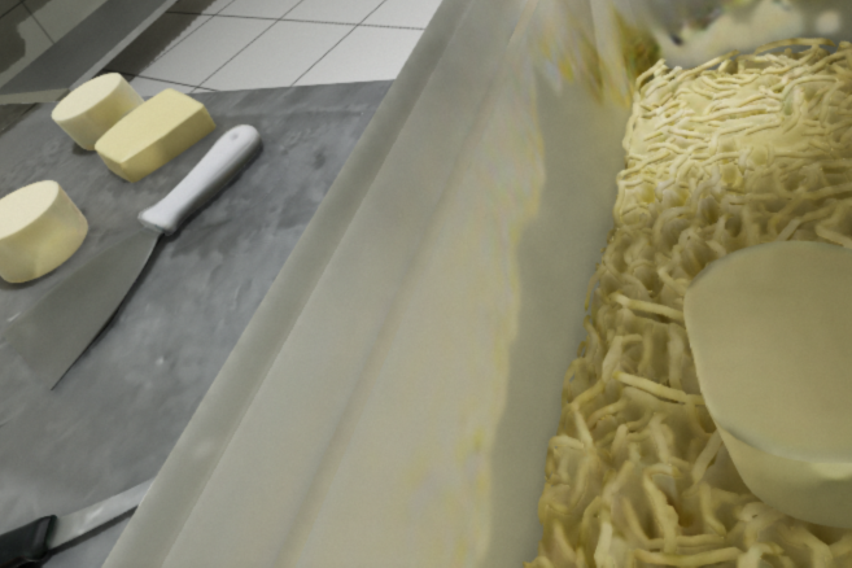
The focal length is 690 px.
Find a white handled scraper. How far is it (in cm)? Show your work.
Location: (47, 344)
Edge pixels: (25, 363), (257, 131)
Span in pixels = √((257 - 25)² + (363 - 131)²) = 328 px
True span ≈ 22.7 cm
Depth = focal length · true span / span in pixels = 690 · 22.7 / 328 = 47.8 cm
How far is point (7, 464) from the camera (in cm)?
39.4
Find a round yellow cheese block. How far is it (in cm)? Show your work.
Location: (791, 406)
Edge pixels: (803, 241), (803, 520)
Span in pixels = 520 - 241 = 279 px
True span ≈ 7.8 cm
Depth = focal length · true span / span in pixels = 690 · 7.8 / 279 = 19.3 cm
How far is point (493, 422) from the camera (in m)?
0.205
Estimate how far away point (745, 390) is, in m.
0.183
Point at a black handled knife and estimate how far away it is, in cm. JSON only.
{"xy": [17, 547], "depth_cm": 33.7}
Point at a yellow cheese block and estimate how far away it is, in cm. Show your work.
Location: (138, 145)
Edge pixels: (106, 165), (200, 102)
Span in pixels = √((200 - 106)² + (165 - 102)²) = 113 px
True span ≈ 9.7 cm
Depth = focal length · true span / span in pixels = 690 · 9.7 / 113 = 59.2 cm
